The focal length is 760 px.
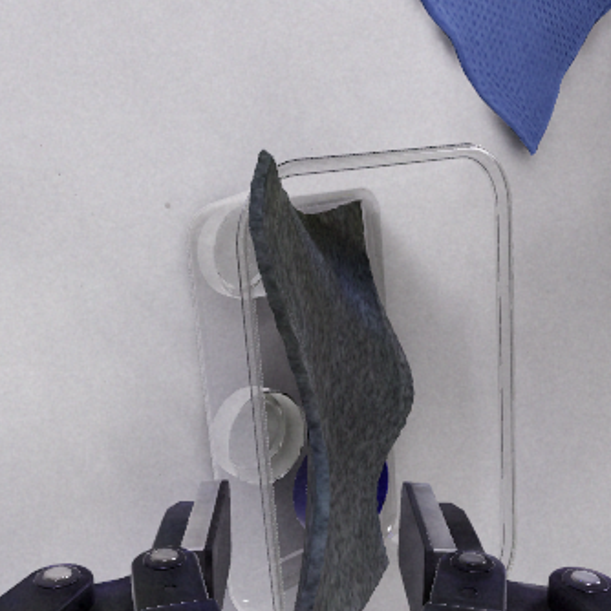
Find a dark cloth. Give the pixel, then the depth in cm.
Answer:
(344, 524), 25.0 cm

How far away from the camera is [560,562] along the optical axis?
0.41 metres

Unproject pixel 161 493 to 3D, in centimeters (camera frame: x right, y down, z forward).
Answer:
(-4.7, 6.2, 24.6)

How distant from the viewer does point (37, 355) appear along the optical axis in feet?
0.71

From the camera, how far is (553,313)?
379 mm

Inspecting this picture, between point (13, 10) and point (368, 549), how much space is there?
201mm

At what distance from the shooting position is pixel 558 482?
0.40 metres

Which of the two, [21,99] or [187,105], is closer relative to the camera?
[21,99]

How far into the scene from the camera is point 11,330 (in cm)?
21.1

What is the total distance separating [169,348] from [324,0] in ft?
0.43

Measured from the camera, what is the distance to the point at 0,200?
0.21m

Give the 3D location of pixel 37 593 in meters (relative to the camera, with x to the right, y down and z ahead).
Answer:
(-0.045, 0.049, 0.124)

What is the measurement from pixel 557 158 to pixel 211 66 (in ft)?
0.63

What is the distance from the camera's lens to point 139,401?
9.38 inches

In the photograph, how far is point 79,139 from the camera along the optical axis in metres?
0.22

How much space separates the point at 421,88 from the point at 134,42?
123 millimetres
